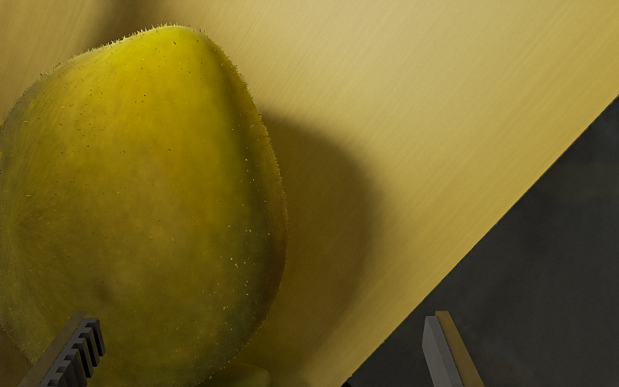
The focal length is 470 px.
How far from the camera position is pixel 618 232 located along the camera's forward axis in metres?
0.827

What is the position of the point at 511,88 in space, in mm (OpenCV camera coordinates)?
(93, -48, 215)

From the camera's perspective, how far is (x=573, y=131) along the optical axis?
0.204m

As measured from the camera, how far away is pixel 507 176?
217 mm

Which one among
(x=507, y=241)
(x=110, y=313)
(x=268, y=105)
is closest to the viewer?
(x=110, y=313)

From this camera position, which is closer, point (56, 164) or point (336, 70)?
point (56, 164)

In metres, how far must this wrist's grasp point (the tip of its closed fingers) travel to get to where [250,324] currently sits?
0.090

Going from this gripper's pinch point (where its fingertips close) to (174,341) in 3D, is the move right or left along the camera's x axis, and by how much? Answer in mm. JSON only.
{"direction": "left", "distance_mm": 47}

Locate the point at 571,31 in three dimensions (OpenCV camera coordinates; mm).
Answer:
(113, -70, 202)

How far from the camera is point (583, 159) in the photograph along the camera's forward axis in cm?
84.8

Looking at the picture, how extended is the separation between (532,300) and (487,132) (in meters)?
0.796

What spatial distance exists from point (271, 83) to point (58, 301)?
160 mm

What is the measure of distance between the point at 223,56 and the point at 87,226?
88mm

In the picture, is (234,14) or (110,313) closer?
(110,313)

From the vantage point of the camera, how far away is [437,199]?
23.3 cm

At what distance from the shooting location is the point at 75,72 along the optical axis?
19.7cm

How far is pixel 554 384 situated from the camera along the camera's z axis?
2.906ft

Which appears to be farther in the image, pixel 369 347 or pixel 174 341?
pixel 369 347

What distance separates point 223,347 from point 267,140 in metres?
0.101

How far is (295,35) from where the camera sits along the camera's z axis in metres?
0.268

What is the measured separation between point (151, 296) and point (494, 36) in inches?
7.59

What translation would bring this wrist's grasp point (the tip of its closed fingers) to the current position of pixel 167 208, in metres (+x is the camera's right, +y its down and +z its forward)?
(-0.041, -0.034, 0.046)

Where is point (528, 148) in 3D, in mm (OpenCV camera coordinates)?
(100, -20, 212)

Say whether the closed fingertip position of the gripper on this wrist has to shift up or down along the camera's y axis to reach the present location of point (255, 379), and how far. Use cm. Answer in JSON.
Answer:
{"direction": "down", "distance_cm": 5.8}

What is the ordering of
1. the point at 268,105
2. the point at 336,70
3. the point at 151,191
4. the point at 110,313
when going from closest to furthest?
the point at 151,191, the point at 110,313, the point at 336,70, the point at 268,105

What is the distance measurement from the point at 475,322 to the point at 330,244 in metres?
0.797

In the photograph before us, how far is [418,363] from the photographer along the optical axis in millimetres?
1012
